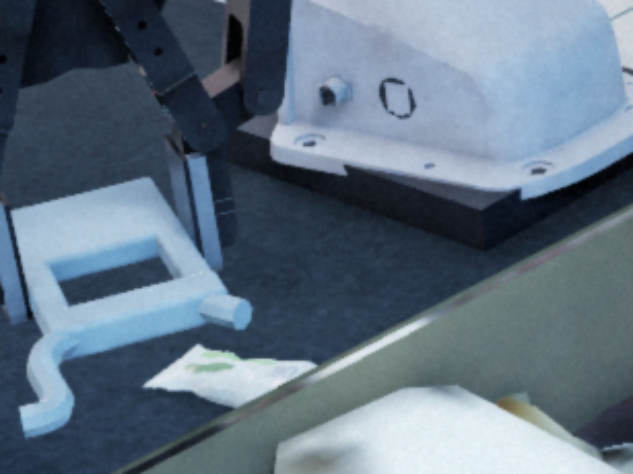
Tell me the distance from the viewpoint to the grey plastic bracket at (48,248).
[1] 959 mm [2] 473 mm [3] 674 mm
3
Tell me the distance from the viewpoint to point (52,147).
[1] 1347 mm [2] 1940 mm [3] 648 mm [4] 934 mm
1
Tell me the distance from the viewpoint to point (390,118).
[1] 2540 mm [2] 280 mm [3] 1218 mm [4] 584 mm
3
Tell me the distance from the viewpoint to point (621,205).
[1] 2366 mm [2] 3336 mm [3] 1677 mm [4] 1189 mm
4
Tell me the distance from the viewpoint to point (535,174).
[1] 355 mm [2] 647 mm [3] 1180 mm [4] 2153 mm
3
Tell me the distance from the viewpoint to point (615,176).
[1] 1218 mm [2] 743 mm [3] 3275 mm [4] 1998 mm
1
